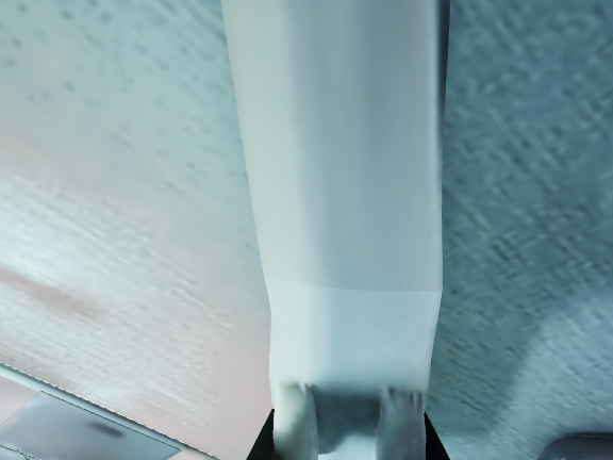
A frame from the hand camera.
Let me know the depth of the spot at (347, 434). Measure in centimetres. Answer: 13.6 cm
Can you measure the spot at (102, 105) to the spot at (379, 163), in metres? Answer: 0.075 m
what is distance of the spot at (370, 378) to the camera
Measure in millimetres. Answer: 117 mm
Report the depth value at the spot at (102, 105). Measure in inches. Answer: 5.2 in
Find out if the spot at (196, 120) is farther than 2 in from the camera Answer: Yes
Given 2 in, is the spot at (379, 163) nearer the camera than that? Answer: No
